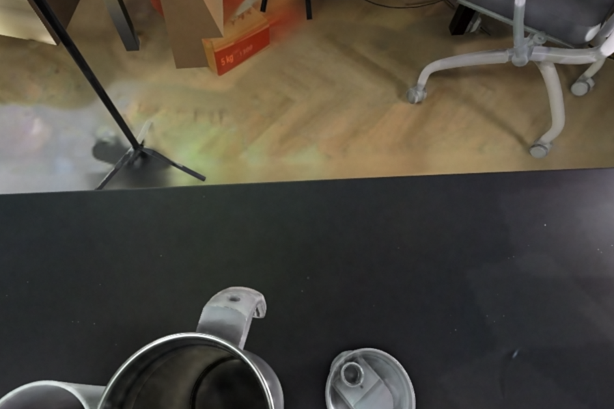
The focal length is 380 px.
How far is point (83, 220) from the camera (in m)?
0.46
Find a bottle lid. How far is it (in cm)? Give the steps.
Pixel: (366, 395)
Edges: (325, 397), (414, 397)
Apparent size = 414 - 325 = 89 px
Real size ~ 8.7 cm
Depth = focal length * real size / apparent size = 380 * 8.7 / 89 = 37.1 cm
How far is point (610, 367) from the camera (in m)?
0.39
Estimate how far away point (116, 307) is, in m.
0.42
